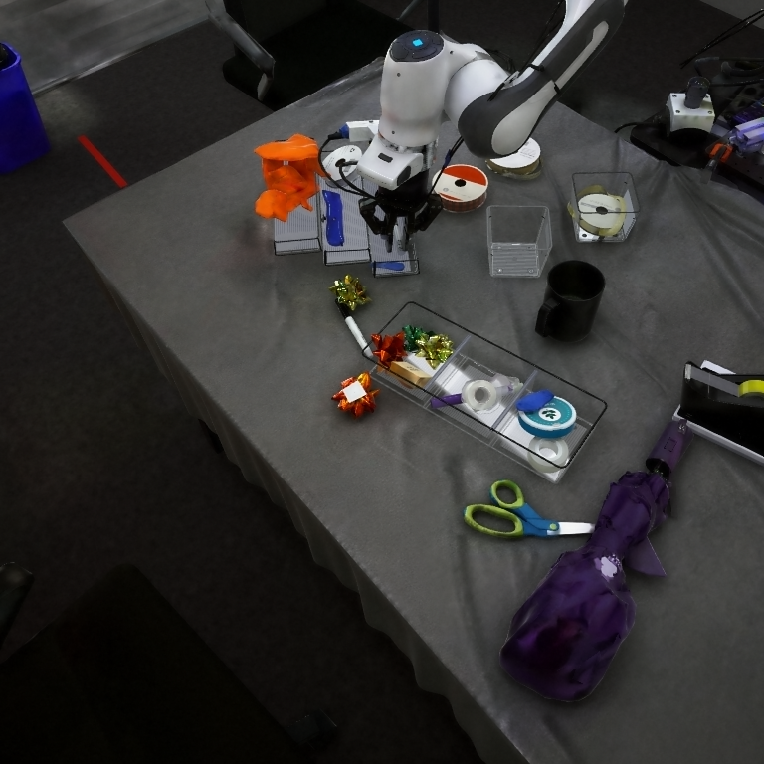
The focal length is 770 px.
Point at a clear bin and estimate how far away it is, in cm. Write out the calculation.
Position in the image: (586, 186)
Edge pixels: (605, 172), (605, 241)
Apparent span = 241 - 172 = 69 px
Real span ≈ 11.7 cm
Distance from the camera = focal length × real span / apparent span = 770 × 11.7 / 69 = 130.6 cm
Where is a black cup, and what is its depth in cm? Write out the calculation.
Position in the image: (583, 296)
Edge pixels: (560, 342), (581, 260)
Apparent span = √((581 - 560)² + (342 - 260)²) = 85 px
Real span ≈ 12.4 cm
Distance from the camera = focal length × real span / apparent span = 770 × 12.4 / 85 = 112.3 cm
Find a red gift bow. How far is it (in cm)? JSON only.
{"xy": [387, 351], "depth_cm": 114.7}
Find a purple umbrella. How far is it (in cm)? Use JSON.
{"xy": [555, 619], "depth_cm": 85.3}
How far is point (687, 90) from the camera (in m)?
1.404
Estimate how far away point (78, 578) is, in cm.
175.9
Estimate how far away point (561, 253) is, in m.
1.298
